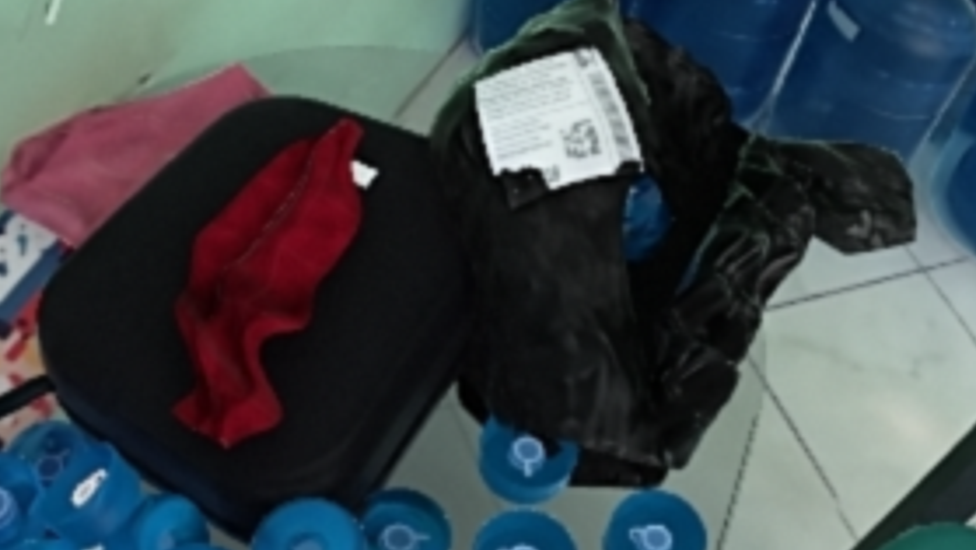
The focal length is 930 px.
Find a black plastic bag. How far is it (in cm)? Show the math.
Pixel: (578, 82)
Edge pixels: (469, 67), (748, 351)
Span in pixels = √((748 - 469)² + (351 - 67)²) = 398 px
Real span ≈ 24.8 cm
Distance = focal length · real span / span in pixels = 930 · 24.8 / 398 = 57.9 cm
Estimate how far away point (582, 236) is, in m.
0.511
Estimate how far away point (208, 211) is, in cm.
50.1
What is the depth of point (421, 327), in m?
0.503
